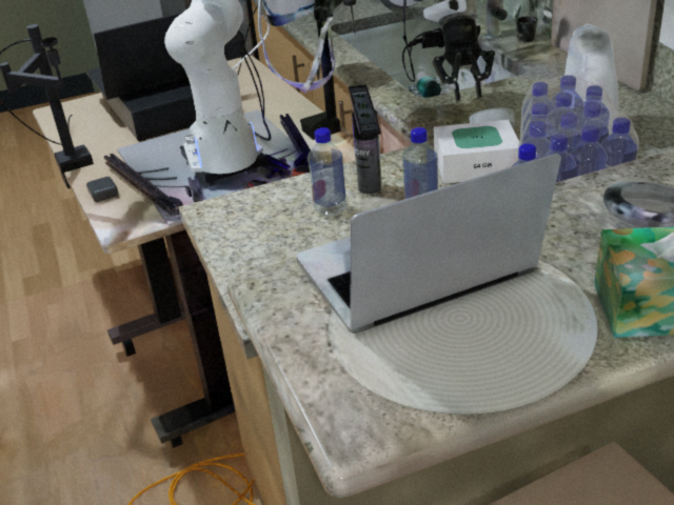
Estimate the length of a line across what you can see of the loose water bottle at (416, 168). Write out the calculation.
Real size ≈ 6.3 cm
Edges: (403, 169), (436, 168)
Size in pixels = √((436 - 403)² + (169 - 168)²) = 33 px
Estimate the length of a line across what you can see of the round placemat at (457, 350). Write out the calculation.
Real size ≈ 35.7 cm
Edges: (350, 376), (595, 317)
Size in pixels = √((595 - 350)² + (376 - 317)²) = 252 px
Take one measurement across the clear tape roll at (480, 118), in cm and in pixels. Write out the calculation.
Real size ≈ 9.0 cm
Edges: (472, 113), (513, 117)
Size in pixels = √((513 - 472)² + (117 - 113)²) = 41 px
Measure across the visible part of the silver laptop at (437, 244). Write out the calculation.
Real size ≈ 36.7 cm
Edges: (315, 287), (550, 206)
Size in pixels = √((550 - 315)² + (287 - 206)²) = 249 px
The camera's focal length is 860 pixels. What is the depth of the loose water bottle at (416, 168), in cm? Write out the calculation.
Depth = focal length · real size / size in pixels = 860 · 6.3 / 33 = 164.2 cm
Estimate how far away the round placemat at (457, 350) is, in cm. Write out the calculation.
Depth = focal length · real size / size in pixels = 860 · 35.7 / 252 = 121.8 cm
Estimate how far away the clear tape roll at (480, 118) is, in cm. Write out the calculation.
Depth = focal length · real size / size in pixels = 860 · 9.0 / 41 = 188.8 cm
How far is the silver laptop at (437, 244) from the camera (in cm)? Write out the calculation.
Depth = focal length · real size / size in pixels = 860 · 36.7 / 249 = 126.8 cm
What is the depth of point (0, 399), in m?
2.636
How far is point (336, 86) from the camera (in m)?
2.524
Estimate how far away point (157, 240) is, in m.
2.560
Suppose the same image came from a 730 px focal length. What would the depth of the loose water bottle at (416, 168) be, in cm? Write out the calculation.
Depth = focal length · real size / size in pixels = 730 · 6.3 / 33 = 139.4 cm
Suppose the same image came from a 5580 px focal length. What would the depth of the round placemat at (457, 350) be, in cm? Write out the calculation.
Depth = focal length · real size / size in pixels = 5580 · 35.7 / 252 = 790.5 cm
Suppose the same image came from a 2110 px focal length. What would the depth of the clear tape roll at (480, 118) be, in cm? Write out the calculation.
Depth = focal length · real size / size in pixels = 2110 · 9.0 / 41 = 463.2 cm
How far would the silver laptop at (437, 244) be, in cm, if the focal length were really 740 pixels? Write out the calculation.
Depth = focal length · real size / size in pixels = 740 · 36.7 / 249 = 109.1 cm
